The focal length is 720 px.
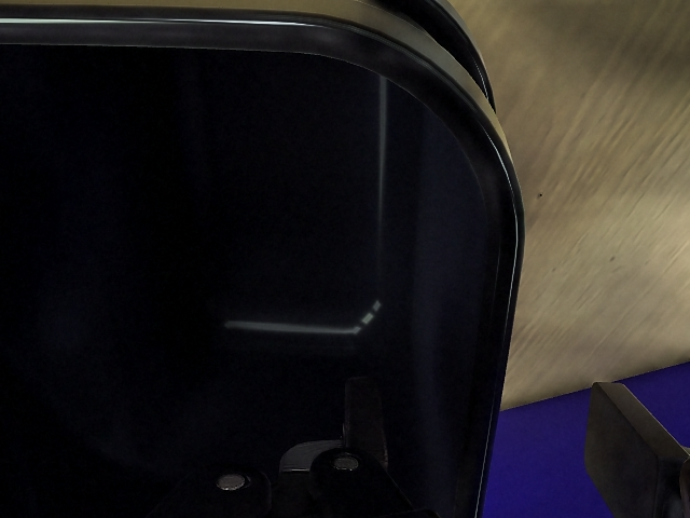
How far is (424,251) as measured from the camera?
0.775 ft

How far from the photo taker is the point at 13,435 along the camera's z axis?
0.193 meters

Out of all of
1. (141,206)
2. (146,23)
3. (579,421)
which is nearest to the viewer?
(146,23)

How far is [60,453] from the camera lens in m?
0.221

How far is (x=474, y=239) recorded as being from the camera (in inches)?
5.07

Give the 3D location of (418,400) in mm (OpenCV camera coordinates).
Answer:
(26, 49, 250)

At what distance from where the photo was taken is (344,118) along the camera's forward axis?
273 millimetres

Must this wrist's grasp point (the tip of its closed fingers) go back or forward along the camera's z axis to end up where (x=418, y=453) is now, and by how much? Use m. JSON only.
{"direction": "forward", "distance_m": 0.074}

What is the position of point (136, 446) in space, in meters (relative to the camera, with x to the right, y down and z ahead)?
(-0.076, 0.068, 0.263)

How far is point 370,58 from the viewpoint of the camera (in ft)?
0.323

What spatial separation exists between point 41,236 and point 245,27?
12.9cm

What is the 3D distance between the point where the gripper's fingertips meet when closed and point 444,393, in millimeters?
9

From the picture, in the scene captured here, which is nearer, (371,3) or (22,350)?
(371,3)

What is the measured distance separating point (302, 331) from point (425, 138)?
0.382 feet

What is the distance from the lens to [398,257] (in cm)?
29.5

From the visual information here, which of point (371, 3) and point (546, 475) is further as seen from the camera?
point (546, 475)

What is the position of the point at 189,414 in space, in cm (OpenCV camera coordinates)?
(-6.2, 6.2, 28.6)

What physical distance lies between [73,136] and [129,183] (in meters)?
0.046

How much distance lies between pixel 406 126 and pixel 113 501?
166 millimetres

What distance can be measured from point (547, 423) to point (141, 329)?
219 mm

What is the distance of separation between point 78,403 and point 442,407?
0.404 feet

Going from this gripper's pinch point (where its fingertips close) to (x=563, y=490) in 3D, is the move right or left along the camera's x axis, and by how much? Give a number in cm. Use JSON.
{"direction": "right", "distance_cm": 7.1}

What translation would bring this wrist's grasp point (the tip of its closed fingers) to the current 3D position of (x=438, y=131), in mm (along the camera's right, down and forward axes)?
(-6, -71, 30)

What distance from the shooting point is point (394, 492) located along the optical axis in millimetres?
110

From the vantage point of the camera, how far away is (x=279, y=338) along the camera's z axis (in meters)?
0.320

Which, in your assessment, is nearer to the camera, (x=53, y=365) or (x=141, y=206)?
(x=53, y=365)

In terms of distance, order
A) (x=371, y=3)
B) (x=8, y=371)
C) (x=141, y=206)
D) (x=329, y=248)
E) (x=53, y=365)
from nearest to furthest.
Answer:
(x=371, y=3) → (x=8, y=371) → (x=53, y=365) → (x=141, y=206) → (x=329, y=248)
